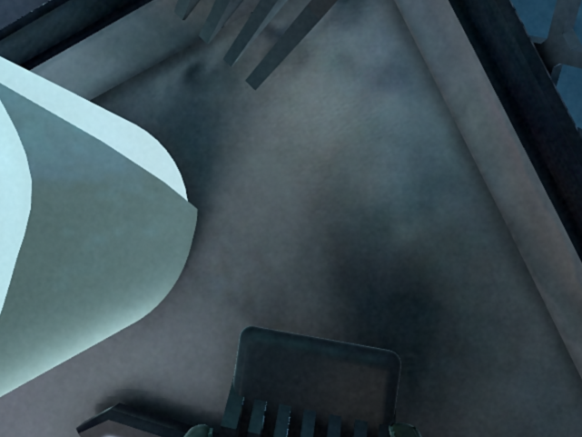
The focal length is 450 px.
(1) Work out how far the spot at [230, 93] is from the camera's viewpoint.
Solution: 13.3 centimeters
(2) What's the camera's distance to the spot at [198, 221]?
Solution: 13.4 centimeters
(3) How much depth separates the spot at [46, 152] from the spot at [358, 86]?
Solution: 6.9 centimeters
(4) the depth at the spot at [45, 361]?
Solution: 7.7 centimeters
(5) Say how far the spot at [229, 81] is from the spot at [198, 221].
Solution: 4.3 centimeters
